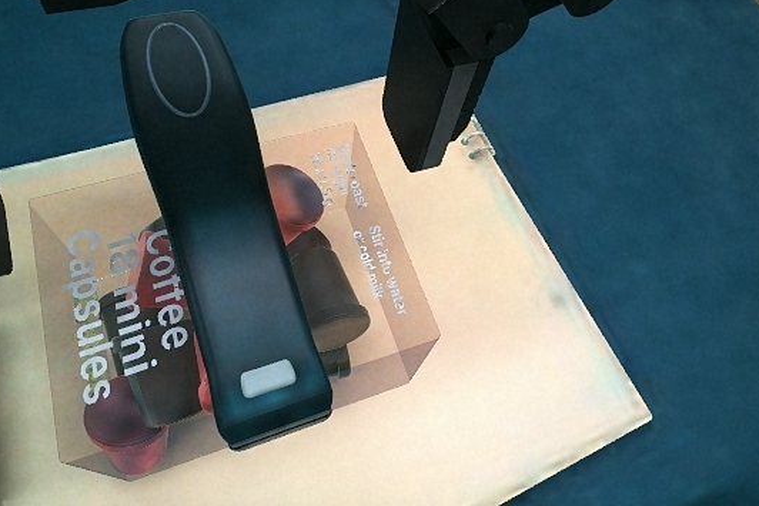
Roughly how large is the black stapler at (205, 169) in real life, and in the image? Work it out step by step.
Actual span ≈ 11.8 cm
Edge pixels: (161, 13), (282, 435)
Span in the image = √((282 - 161)² + (435 - 13)²) = 439 px
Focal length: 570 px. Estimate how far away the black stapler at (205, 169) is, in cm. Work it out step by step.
Depth = focal length · actual span / span in the image = 570 · 11.8 / 439 = 15.3 cm
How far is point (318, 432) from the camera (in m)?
0.23
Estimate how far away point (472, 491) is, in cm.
22.8
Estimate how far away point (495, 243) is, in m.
0.28
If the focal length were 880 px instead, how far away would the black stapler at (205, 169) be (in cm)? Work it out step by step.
Depth = focal length · actual span / span in the image = 880 · 11.8 / 439 = 23.7 cm
